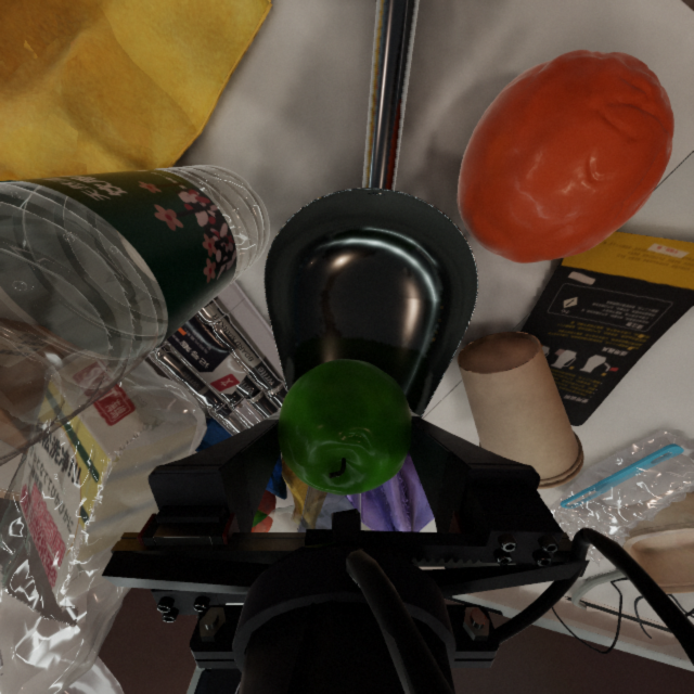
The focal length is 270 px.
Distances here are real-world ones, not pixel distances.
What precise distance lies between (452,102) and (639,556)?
1.912 feet

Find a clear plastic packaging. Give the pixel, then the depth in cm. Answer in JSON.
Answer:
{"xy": [613, 501], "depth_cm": 26.9}

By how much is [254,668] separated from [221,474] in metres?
0.053

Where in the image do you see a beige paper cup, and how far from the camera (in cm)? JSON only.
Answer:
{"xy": [509, 367], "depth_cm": 18.2}

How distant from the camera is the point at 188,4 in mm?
129

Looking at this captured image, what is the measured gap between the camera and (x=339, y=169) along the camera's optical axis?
16.6cm

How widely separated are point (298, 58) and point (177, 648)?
0.628 meters

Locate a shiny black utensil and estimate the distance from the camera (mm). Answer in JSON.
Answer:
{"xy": [348, 282], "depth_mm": 199}

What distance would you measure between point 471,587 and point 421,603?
1.43 inches

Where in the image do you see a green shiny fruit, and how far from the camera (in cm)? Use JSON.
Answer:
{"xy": [334, 402], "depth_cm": 14.0}

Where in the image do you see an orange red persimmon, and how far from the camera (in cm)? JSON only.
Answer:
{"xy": [518, 165], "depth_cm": 10.2}

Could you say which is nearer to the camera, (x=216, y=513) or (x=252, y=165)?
(x=216, y=513)

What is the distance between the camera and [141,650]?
0.353m

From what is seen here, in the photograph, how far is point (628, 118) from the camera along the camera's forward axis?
0.089m

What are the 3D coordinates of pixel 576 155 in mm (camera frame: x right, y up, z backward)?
(78, 65, -93)

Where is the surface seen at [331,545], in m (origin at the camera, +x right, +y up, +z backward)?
(-0.005, -0.058, -0.080)

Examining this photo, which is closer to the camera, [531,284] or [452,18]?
[452,18]

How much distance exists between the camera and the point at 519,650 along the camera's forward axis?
53.9 cm

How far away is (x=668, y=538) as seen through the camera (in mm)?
362

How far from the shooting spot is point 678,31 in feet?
0.401

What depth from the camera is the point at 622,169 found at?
0.306 ft

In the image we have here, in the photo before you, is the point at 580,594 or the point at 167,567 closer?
the point at 167,567
